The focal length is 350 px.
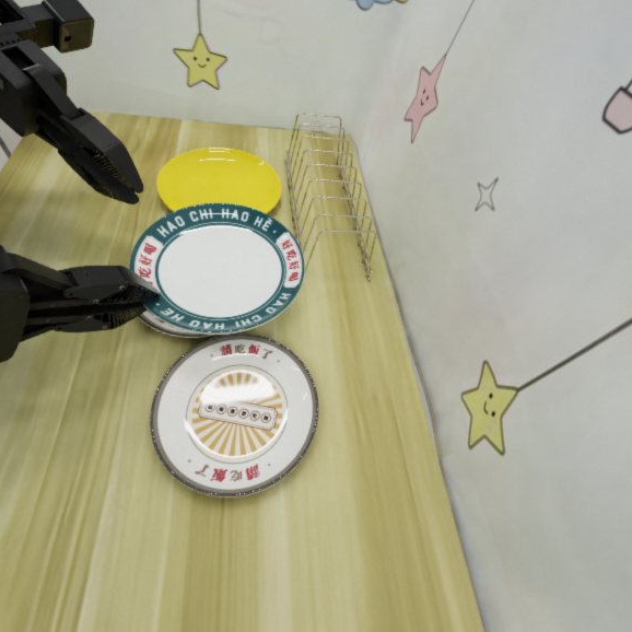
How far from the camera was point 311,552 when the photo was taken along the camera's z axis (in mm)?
340

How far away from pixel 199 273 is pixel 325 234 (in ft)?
0.783

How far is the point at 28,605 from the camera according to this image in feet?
0.962

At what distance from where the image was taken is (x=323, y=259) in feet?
1.792

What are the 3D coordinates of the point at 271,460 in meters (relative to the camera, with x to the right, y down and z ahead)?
(-0.046, 0.151, 0.371)

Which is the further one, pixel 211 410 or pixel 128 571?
pixel 211 410

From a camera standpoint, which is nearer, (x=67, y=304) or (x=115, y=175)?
(x=67, y=304)

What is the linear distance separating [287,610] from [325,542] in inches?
2.38

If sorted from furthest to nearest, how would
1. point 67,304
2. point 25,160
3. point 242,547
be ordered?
point 25,160 > point 242,547 > point 67,304

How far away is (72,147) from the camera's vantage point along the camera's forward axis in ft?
1.335

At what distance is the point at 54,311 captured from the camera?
12.08 inches

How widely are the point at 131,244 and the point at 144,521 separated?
35.9 centimetres

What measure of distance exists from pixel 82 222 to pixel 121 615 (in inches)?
18.86

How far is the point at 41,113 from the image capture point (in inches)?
14.65

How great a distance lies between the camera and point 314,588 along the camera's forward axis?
1.070 ft

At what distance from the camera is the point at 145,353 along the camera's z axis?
0.421 metres

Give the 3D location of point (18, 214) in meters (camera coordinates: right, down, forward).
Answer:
(-0.430, -0.147, 0.504)
